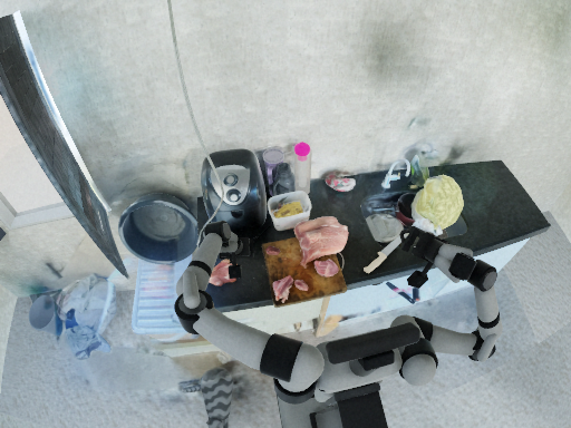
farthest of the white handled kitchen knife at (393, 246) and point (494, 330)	white handled kitchen knife at (393, 246)
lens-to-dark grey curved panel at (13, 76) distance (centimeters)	54.3
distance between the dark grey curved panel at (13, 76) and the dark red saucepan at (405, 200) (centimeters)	181.0
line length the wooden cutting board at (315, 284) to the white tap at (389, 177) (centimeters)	71.2
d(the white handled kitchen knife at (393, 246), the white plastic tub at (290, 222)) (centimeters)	47.6
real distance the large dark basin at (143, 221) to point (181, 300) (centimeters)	108.2
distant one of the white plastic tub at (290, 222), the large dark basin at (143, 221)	large dark basin
